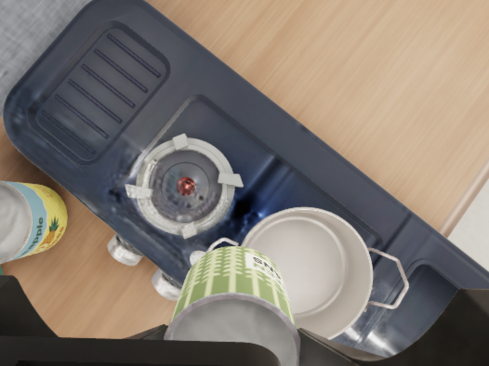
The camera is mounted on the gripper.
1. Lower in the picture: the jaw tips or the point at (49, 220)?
the jaw tips
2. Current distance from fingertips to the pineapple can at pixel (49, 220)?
18.9 centimetres
